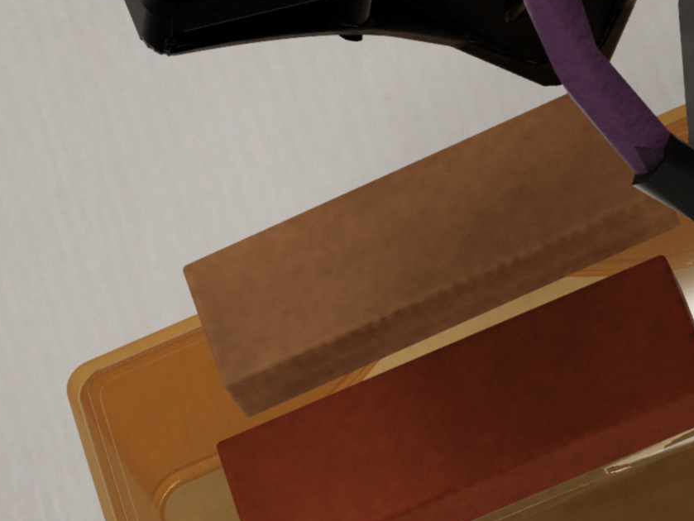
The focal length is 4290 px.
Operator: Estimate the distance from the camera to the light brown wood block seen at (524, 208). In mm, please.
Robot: The camera is 801 mm from the light brown wood block seen at (524, 208).
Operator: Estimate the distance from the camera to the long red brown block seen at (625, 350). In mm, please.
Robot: The camera is 781 mm from the long red brown block seen at (625, 350).
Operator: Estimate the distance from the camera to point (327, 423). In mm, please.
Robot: The camera is 792 mm from point (327, 423).
